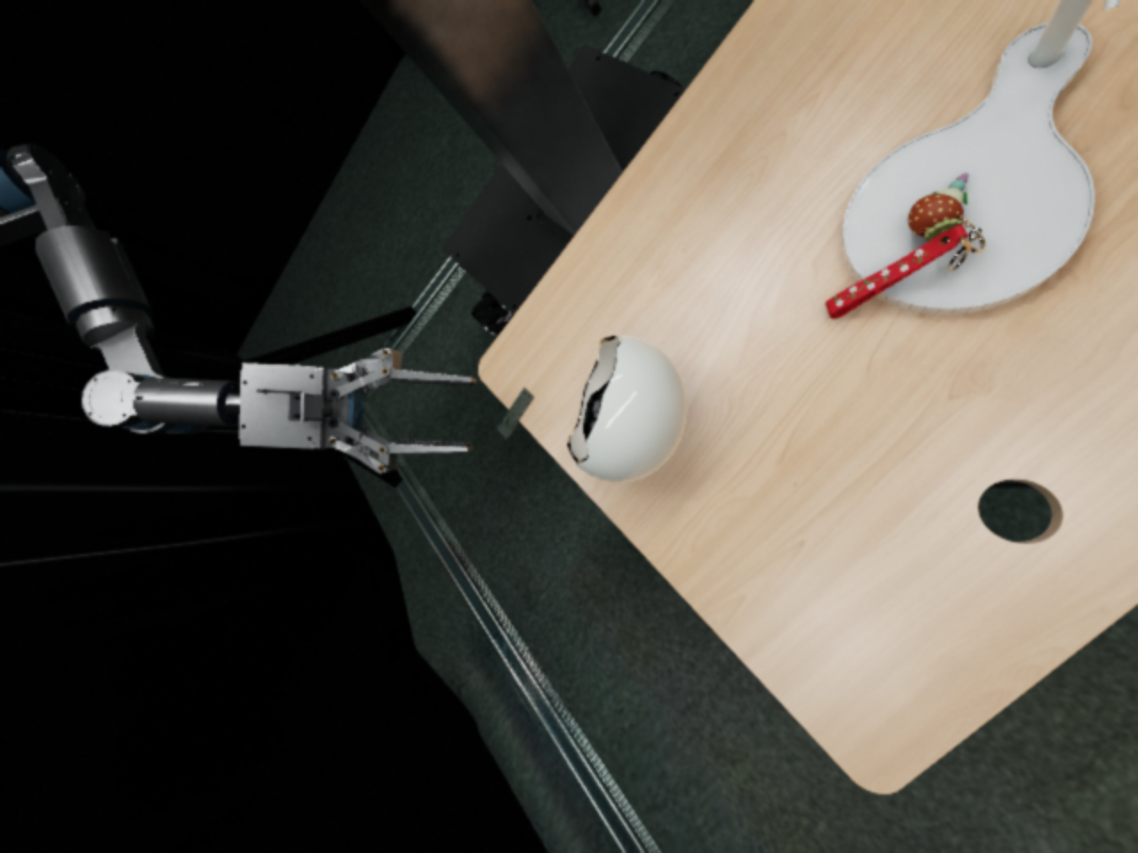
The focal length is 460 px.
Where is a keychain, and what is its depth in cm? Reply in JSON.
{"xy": [925, 219], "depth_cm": 37.8}
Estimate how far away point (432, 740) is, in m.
1.155
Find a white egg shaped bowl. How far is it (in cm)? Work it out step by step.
Position in the image: (612, 422)
Edges: (610, 481), (654, 346)
Size in pixels = sqrt((654 - 610)^2 + (481 - 346)^2) = 142 px
Physical size ≈ 12.8 cm
Distance = focal length * physical size / size in pixels = 460 * 12.8 / 142 = 41.5 cm
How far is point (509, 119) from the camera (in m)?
0.646
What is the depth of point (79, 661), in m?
0.823
